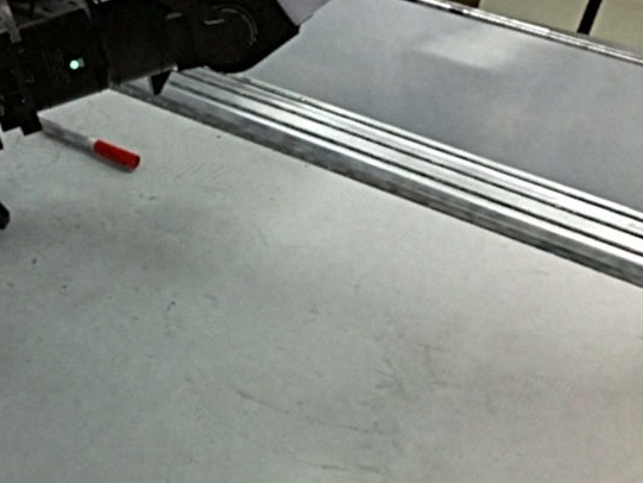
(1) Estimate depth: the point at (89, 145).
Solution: That's 0.682 m.
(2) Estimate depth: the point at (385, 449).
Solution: That's 0.455 m.
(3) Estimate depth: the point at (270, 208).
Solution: That's 0.660 m.
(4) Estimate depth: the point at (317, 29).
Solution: That's 1.038 m.
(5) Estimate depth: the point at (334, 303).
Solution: That's 0.565 m.
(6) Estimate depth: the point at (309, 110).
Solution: That's 0.812 m.
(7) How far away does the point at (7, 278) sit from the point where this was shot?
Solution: 0.515 m, roughly.
